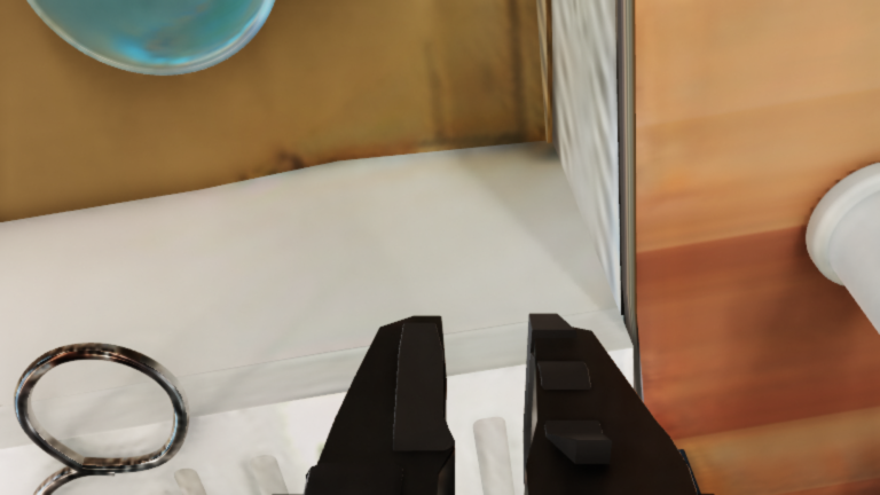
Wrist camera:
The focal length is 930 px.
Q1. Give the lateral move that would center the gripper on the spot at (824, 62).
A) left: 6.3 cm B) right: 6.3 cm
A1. B) right: 6.3 cm

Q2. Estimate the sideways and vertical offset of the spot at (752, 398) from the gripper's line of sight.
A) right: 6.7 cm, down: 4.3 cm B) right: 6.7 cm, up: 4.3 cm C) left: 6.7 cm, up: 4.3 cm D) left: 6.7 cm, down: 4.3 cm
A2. A) right: 6.7 cm, down: 4.3 cm

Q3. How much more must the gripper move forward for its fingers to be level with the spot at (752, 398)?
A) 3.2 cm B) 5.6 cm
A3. B) 5.6 cm

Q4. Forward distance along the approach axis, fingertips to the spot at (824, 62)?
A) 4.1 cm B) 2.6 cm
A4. A) 4.1 cm

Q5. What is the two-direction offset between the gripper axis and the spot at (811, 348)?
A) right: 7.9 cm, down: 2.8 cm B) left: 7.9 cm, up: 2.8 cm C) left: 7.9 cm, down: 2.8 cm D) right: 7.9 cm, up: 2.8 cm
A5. A) right: 7.9 cm, down: 2.8 cm

